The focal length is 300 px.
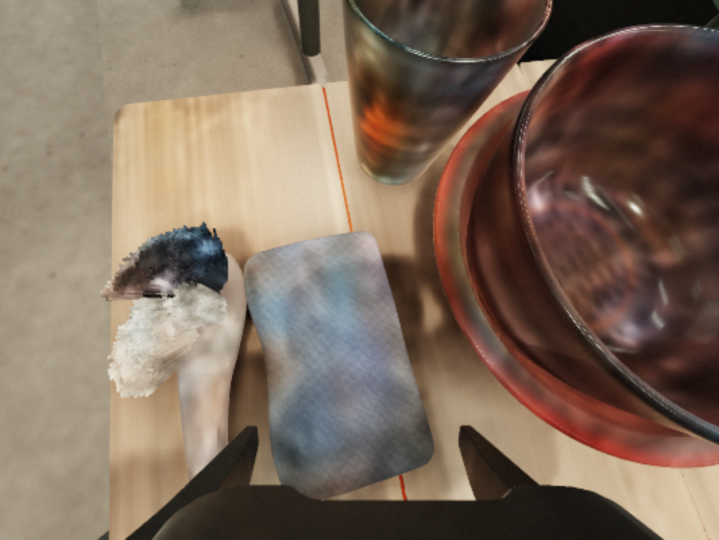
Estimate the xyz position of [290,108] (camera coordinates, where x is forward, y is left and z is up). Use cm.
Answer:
(20.4, 4.8, 11.0)

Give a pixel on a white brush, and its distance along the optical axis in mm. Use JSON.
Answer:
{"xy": [188, 274], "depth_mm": 130}

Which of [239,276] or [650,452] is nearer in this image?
[650,452]

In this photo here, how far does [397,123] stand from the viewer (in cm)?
13.0

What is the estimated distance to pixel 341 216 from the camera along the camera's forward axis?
0.188m

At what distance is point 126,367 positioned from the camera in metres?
0.130

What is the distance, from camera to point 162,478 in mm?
144

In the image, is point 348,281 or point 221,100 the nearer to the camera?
point 348,281

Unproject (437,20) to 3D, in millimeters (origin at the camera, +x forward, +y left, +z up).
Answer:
(149, -38, 121)

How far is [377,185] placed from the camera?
0.641 ft

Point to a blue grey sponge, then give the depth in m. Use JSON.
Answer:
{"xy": [325, 354], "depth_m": 0.139}

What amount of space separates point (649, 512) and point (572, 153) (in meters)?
0.189

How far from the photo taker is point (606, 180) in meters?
0.165

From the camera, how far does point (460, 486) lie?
0.157m

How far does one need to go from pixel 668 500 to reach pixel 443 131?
0.726 ft

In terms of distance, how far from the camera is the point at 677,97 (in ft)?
0.437

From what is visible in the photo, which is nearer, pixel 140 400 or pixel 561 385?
pixel 561 385

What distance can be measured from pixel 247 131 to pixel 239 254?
0.280 ft

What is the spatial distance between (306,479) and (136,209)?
175 mm
